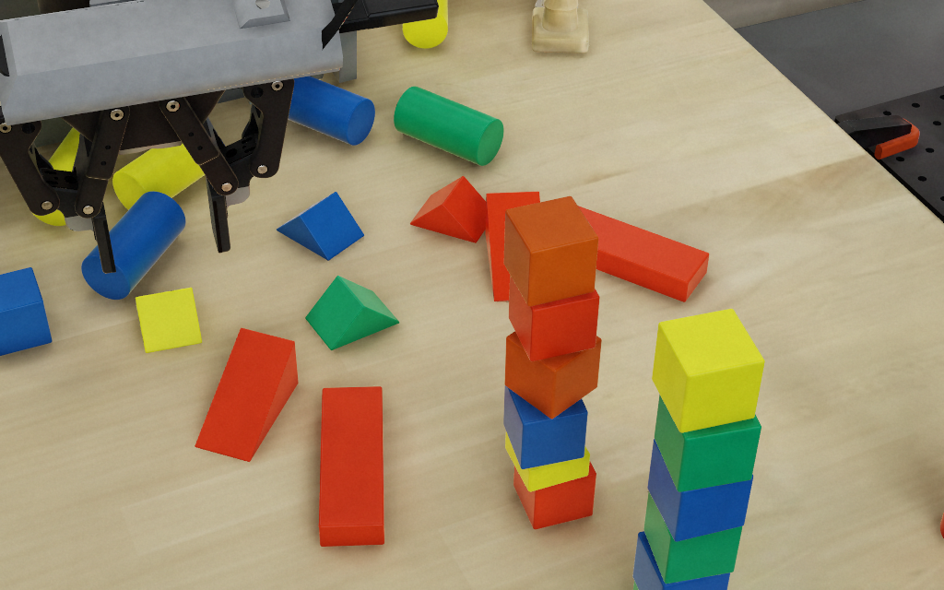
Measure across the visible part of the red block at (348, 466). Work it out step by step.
True size ≈ 2.9 cm
Endpoints: (320, 466), (383, 466)
Apparent size = 383 - 320 = 63 px
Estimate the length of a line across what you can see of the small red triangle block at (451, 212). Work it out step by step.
True size ≈ 3.5 cm
Endpoints: (445, 234), (462, 176)
Apparent size = √((462 - 445)² + (234 - 176)²) = 60 px
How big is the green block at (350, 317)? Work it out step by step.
True size ≈ 3.3 cm
Endpoints: (327, 289), (365, 336)
Apparent size = √((365 - 327)² + (336 - 289)²) = 60 px
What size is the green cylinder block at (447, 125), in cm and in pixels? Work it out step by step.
True size ≈ 6.7 cm
Endpoints: (396, 105), (500, 146)
Apparent size = √((500 - 396)² + (146 - 105)²) = 112 px
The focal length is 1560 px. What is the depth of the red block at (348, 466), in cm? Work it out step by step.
Distance from the camera = focal length × true size / apparent size = 1560 × 2.9 / 63 = 71.8 cm
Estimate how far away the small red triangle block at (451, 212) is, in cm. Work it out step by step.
Distance from the camera = focal length × true size / apparent size = 1560 × 3.5 / 60 = 91.0 cm
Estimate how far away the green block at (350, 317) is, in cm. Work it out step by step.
Distance from the camera = focal length × true size / apparent size = 1560 × 3.3 / 60 = 85.8 cm
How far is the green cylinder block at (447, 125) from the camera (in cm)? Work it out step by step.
Distance from the camera = focal length × true size / apparent size = 1560 × 6.7 / 112 = 93.3 cm
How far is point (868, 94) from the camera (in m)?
1.163
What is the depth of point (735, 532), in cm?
60.6
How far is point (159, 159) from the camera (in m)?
0.877
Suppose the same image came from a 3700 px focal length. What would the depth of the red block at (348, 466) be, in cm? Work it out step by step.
Distance from the camera = focal length × true size / apparent size = 3700 × 2.9 / 63 = 170.3 cm
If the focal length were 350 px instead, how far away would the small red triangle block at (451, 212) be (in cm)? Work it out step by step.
Distance from the camera = focal length × true size / apparent size = 350 × 3.5 / 60 = 20.4 cm
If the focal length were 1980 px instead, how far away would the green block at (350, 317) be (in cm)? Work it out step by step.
Distance from the camera = focal length × true size / apparent size = 1980 × 3.3 / 60 = 108.9 cm
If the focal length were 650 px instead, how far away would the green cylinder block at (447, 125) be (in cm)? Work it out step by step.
Distance from the camera = focal length × true size / apparent size = 650 × 6.7 / 112 = 38.9 cm
